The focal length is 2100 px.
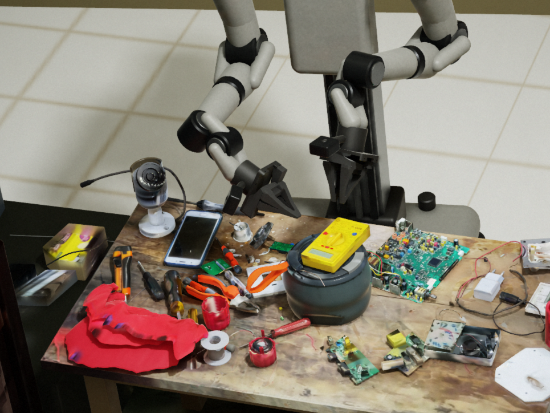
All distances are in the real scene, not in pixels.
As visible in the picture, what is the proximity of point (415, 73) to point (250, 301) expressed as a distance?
1.773 ft

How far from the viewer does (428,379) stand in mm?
3814

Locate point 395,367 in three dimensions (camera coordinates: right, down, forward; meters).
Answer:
(0.220, 0.294, 3.832)

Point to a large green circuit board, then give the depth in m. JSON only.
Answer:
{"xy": [414, 250], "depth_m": 4.100}

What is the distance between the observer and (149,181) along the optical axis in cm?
414.5

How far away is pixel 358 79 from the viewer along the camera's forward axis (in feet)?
12.788

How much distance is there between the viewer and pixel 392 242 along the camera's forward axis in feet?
13.503

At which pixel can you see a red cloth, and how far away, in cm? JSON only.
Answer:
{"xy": [135, 351], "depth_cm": 391.9}

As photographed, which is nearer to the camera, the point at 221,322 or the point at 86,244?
the point at 221,322

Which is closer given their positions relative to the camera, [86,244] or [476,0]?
[86,244]

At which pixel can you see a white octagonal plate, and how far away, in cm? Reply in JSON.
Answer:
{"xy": [524, 379], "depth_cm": 378.6}

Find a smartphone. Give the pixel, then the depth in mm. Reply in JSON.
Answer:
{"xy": [190, 235], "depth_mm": 4193}

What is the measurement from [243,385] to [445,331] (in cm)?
38.5

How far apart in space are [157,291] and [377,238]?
1.478ft

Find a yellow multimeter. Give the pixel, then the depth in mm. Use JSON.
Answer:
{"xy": [333, 256], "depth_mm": 3891}

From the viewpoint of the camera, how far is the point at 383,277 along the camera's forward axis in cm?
403.5

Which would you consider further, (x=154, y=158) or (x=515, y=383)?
(x=154, y=158)

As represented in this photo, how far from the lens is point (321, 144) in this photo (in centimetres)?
384.3

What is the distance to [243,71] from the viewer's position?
4131 mm

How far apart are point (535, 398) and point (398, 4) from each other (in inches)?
85.00

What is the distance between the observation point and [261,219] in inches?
166.78

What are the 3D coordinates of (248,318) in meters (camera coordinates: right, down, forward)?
(-0.051, 0.213, 3.999)
